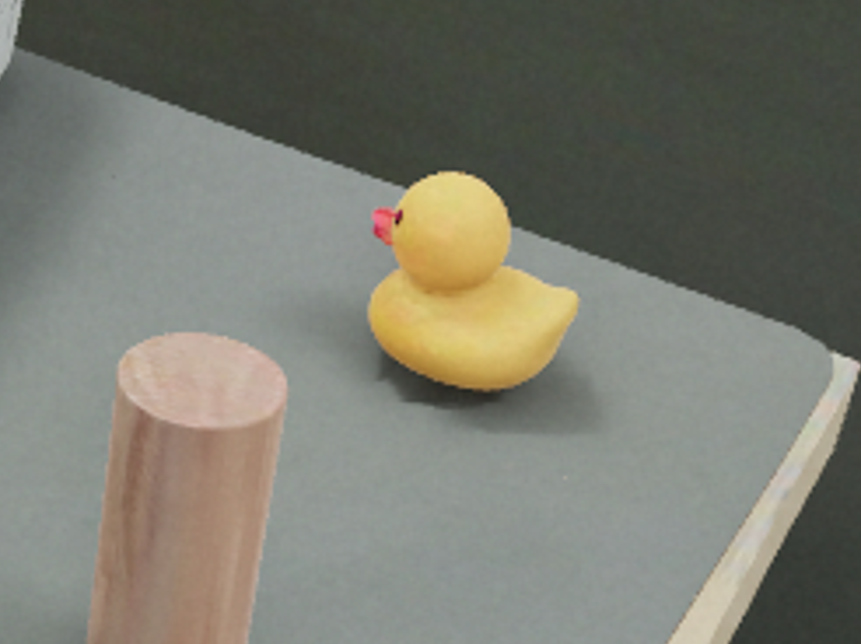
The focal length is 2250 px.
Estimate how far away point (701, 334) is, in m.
0.843
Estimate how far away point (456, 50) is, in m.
1.634
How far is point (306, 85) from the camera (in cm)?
170.4
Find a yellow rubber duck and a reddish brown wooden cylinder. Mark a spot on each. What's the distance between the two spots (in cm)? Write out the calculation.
Yellow rubber duck: at (453, 239), depth ≈ 75.4 cm
Reddish brown wooden cylinder: at (148, 565), depth ≈ 58.0 cm
Gap across the image ≈ 12.7 cm
Depth gap = 75.4 - 58.0 = 17.4 cm
Total distance = √(gap across the image² + depth gap²) = √(12.7² + 17.4²) = 21.5 cm
